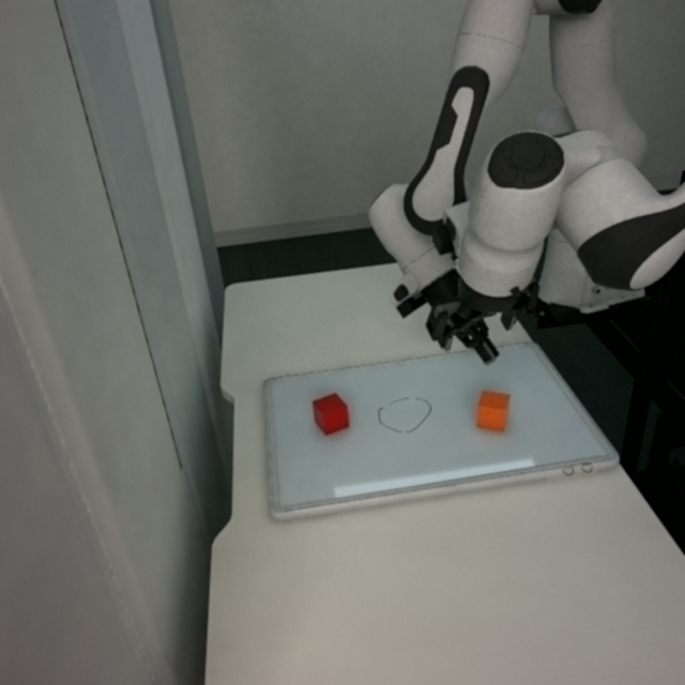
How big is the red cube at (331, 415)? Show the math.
Physical size ~ 6.9 cm
Edges: (324, 396), (337, 431)
Size in the image = sqrt((337 - 324)**2 + (431 - 396)**2) = 37 px
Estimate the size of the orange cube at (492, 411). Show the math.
Physical size ~ 7.0 cm
Edges: (490, 430), (496, 391)
Size in the image = sqrt((496 - 490)**2 + (430 - 391)**2) = 39 px
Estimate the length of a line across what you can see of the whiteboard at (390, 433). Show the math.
Physical size ~ 59.0 cm
Edges: (265, 450), (583, 407)
Size in the image = sqrt((583 - 265)**2 + (450 - 407)**2) = 321 px
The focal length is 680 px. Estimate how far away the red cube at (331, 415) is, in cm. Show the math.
Distance = focal length * physical size / size in the image = 680 * 6.9 / 37 = 126.8 cm
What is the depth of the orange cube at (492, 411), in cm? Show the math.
Distance = focal length * physical size / size in the image = 680 * 7.0 / 39 = 122.1 cm
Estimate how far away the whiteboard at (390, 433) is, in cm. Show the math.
Distance = focal length * physical size / size in the image = 680 * 59.0 / 321 = 125.0 cm
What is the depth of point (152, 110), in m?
1.329
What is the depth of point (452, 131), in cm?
103.6
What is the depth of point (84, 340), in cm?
71.3
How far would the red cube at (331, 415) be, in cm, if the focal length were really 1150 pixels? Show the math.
Distance = focal length * physical size / size in the image = 1150 * 6.9 / 37 = 214.5 cm
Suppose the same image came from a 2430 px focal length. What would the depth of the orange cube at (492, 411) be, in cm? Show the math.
Distance = focal length * physical size / size in the image = 2430 * 7.0 / 39 = 436.2 cm
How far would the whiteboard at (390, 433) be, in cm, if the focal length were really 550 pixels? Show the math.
Distance = focal length * physical size / size in the image = 550 * 59.0 / 321 = 101.1 cm
